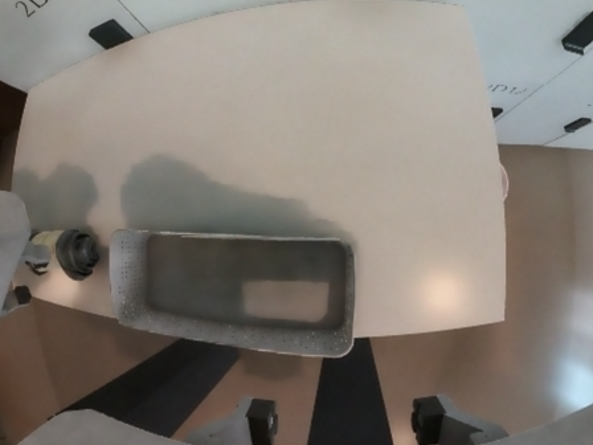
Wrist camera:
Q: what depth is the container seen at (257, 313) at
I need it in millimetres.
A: 292 mm
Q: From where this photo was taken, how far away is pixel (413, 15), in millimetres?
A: 276 mm
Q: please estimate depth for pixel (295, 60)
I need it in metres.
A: 0.297 m
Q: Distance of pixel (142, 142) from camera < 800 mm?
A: yes
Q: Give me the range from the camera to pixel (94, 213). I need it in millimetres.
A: 336 mm
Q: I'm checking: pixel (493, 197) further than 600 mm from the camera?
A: no
